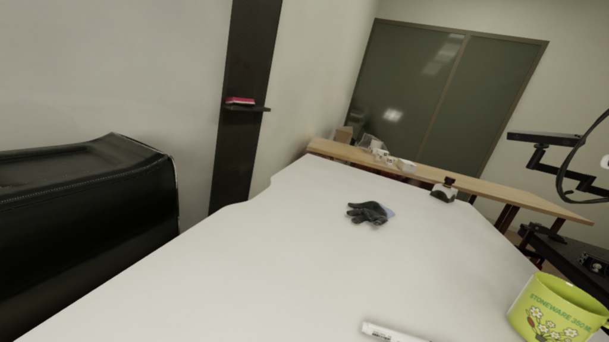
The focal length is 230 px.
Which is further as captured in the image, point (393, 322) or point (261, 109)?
point (261, 109)

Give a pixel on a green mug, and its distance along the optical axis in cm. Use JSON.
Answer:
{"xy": [578, 320], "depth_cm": 32.9}

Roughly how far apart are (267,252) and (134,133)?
502mm

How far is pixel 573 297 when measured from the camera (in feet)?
1.25

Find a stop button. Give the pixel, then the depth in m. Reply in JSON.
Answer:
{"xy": [439, 189], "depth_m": 0.985}

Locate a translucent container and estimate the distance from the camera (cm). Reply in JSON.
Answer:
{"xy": [372, 140], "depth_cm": 191.0}

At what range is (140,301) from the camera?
0.28 meters

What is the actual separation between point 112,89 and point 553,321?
948 millimetres

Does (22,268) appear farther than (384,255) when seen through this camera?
No

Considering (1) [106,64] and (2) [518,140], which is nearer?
(1) [106,64]

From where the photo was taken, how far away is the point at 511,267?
58.3 cm

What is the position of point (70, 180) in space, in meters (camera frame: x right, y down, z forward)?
(-0.334, 0.013, 0.324)

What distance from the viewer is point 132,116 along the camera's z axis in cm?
59.4

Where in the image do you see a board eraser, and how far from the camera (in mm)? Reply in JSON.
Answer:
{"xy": [241, 102], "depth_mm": 903}

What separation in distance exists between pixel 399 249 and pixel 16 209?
644 millimetres

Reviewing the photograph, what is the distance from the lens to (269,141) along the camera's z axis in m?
1.38

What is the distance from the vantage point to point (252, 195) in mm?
1398

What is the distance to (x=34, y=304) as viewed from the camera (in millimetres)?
319

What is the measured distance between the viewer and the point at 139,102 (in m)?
0.60

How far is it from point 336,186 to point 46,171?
714 mm

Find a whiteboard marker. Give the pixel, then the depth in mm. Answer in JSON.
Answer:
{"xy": [385, 335], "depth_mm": 306}

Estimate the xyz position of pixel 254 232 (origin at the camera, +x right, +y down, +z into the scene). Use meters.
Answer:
(-0.102, 0.127, 0.467)
